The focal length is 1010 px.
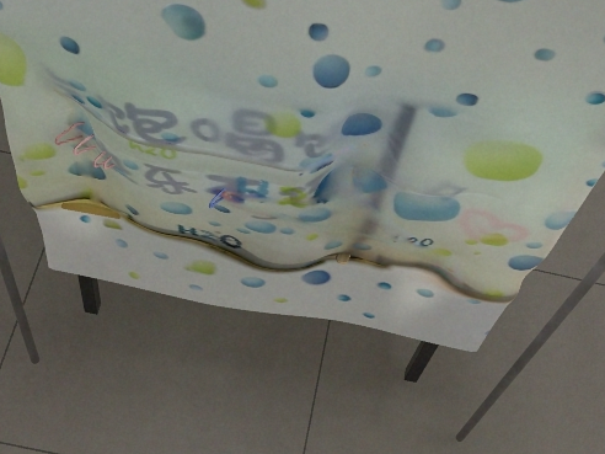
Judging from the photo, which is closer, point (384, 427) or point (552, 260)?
point (384, 427)

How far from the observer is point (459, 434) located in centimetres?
262.7

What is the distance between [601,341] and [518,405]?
1.091 ft

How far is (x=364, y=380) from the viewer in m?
2.71

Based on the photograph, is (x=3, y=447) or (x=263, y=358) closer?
(x=3, y=447)

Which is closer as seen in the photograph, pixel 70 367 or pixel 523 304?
pixel 70 367

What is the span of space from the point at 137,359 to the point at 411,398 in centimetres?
73.0

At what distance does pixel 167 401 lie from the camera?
2626 millimetres

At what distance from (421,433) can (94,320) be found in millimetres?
913

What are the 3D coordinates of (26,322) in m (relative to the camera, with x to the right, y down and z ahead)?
(-0.646, 0.224, 2.418)

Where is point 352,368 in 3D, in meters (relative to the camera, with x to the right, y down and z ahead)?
(0.134, 0.381, 2.721)

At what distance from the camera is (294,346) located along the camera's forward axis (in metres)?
2.73

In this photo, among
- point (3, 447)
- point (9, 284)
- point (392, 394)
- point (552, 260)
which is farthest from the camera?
point (552, 260)

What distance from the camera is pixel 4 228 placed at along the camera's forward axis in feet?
9.21

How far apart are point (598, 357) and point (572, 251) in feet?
1.10

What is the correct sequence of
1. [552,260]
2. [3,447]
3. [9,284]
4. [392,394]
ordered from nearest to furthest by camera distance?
1. [9,284]
2. [3,447]
3. [392,394]
4. [552,260]

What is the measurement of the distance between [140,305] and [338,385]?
1.877ft

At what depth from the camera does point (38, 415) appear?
257.5 centimetres

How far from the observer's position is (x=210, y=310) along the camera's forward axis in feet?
9.05

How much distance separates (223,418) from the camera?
2.62 meters

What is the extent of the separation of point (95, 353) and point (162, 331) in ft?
0.59

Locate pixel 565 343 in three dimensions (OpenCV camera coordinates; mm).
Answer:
(743, 331, 2824)

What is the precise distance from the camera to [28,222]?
282.5cm
